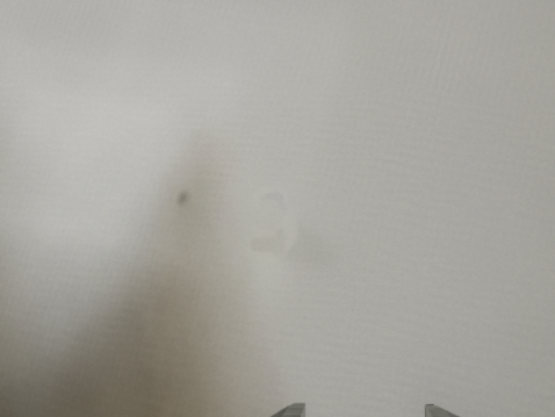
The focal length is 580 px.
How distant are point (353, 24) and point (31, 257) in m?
0.164

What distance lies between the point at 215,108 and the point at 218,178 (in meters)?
0.033

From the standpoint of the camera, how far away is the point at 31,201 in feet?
0.832

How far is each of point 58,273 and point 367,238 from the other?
121 millimetres

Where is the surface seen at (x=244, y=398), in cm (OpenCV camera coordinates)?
(-1.1, 6.6, 20.6)

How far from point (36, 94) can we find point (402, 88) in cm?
16.3

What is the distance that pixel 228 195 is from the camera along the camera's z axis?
0.772 feet

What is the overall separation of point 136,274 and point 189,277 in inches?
0.84

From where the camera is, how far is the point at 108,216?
24.3 cm

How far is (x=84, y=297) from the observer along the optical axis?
0.763ft

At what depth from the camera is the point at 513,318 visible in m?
0.195

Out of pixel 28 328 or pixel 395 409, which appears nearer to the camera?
pixel 395 409

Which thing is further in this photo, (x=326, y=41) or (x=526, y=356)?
(x=326, y=41)

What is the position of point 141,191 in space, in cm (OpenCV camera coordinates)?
(-5.5, -0.7, 24.5)

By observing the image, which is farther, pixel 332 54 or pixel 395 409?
pixel 332 54

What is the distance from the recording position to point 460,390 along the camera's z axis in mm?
191

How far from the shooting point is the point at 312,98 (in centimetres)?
24.4

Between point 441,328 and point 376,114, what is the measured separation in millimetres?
89

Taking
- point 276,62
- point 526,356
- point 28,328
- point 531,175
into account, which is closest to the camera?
point 526,356

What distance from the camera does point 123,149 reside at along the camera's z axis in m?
0.254

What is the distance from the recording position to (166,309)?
8.81 inches

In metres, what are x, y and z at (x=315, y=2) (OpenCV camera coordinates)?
(0.017, -0.093, 0.261)

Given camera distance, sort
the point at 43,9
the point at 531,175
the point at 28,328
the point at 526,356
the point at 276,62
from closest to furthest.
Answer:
the point at 526,356 < the point at 531,175 < the point at 28,328 < the point at 276,62 < the point at 43,9
